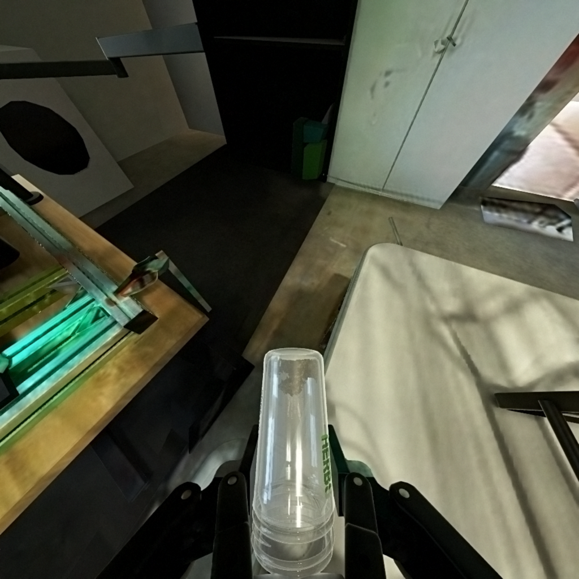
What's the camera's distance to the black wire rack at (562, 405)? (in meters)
0.136 metres
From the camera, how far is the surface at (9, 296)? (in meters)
0.317 metres
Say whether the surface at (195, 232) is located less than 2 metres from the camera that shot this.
yep
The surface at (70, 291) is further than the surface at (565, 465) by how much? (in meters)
0.195 metres
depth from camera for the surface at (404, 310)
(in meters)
0.240 metres
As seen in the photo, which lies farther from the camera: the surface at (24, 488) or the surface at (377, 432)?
the surface at (24, 488)
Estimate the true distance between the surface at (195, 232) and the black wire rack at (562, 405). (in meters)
1.879 metres
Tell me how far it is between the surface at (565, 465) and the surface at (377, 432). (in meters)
0.167 metres
